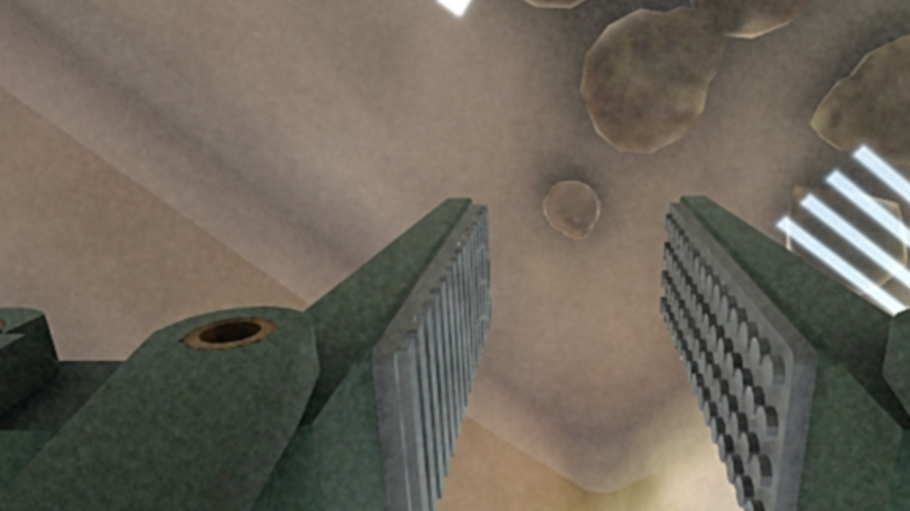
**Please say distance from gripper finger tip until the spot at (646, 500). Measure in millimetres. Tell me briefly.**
The spot at (646, 500) lies roughly 77 millimetres from the fingertips.

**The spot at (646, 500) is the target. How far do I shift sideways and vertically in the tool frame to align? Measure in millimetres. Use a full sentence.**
It's 20 millimetres right and 70 millimetres down in the gripper's frame.

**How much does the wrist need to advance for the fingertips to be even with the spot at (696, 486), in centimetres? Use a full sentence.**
Moving straight along its axis, the tool tip reaches the level of the spot at (696, 486) after 1.9 centimetres.

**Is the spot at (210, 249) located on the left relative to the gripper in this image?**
Yes.

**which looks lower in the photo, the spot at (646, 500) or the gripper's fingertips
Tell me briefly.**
In the photo, the spot at (646, 500) appears lower than the gripper's fingertips.

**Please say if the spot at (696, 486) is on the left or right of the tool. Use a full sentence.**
In the photo, the spot at (696, 486) is found to the right of the gripper.

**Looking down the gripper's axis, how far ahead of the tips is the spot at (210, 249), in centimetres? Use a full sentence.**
The approach depth from the fingertips to the spot at (210, 249) is about 1.2 centimetres.

